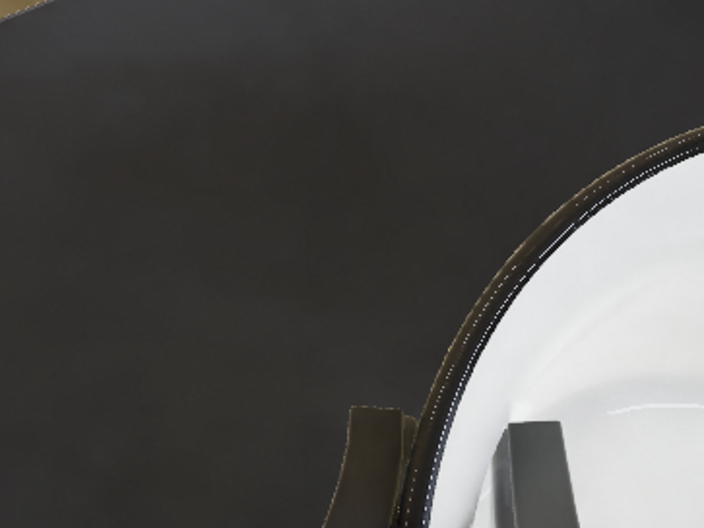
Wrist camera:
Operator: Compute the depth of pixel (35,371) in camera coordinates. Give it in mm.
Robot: about 260 millimetres
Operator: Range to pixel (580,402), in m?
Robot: about 0.194 metres
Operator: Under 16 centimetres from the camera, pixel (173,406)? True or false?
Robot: false
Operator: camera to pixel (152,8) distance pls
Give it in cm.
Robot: about 28.6 centimetres
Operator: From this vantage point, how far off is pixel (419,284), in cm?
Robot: about 27.3 centimetres
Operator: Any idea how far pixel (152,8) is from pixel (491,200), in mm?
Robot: about 81 millimetres
